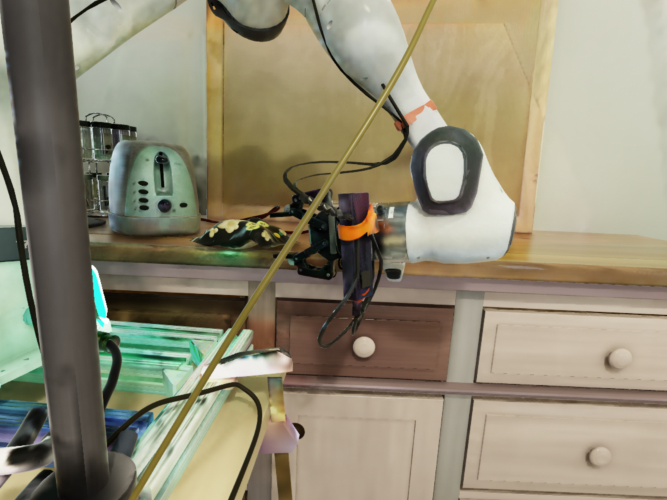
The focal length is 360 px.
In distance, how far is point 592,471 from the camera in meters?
0.75

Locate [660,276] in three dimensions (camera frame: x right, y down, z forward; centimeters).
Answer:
(57.4, 4.6, 63.3)

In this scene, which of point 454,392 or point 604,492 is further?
point 604,492

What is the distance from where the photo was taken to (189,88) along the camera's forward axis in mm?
1051

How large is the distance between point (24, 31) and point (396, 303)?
631mm

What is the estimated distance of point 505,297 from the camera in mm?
691

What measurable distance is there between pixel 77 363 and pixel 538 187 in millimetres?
1215

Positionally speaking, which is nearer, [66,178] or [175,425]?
[66,178]

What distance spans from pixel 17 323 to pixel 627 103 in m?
1.47

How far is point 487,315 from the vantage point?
690 millimetres

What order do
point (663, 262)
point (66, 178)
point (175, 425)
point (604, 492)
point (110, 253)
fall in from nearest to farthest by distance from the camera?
point (66, 178), point (175, 425), point (110, 253), point (663, 262), point (604, 492)

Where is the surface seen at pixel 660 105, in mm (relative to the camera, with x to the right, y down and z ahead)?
(964, -426, 1054)

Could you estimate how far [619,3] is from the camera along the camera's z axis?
1.00 metres

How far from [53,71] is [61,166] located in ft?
0.16

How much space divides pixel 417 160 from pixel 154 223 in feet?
1.67

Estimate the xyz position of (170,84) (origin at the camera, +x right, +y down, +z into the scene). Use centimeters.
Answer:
(-47.9, -48.8, 105.0)

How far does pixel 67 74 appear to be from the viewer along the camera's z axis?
196mm

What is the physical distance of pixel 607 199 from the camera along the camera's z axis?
1.11 meters

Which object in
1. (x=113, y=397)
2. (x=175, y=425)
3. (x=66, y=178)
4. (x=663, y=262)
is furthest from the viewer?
(x=663, y=262)

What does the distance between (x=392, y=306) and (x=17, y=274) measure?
550 mm

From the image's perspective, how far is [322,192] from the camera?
0.23 metres

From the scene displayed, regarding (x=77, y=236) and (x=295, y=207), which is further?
(x=295, y=207)

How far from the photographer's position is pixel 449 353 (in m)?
0.71
